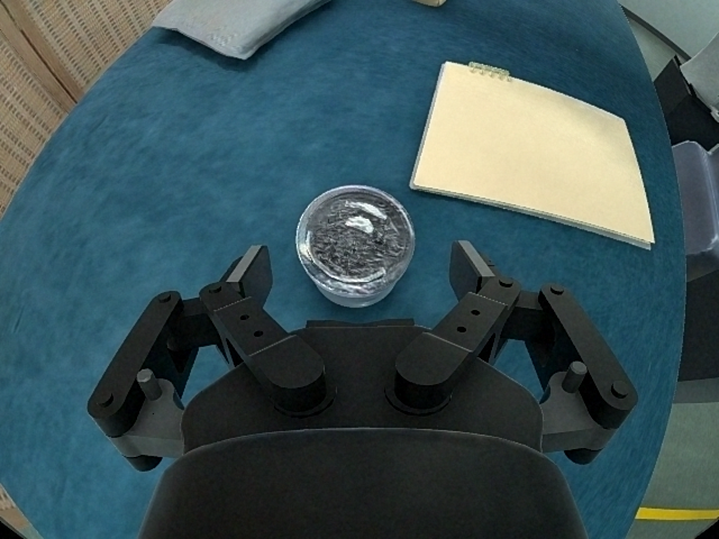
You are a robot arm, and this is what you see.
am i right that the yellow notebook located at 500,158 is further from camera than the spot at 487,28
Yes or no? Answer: no
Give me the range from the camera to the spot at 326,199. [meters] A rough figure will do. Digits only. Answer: 0.16
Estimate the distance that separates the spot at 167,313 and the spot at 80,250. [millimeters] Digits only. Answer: 201
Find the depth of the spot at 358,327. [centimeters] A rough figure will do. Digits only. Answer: 9
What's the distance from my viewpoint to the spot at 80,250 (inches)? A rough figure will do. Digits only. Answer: 8
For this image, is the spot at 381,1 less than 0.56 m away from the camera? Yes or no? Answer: yes
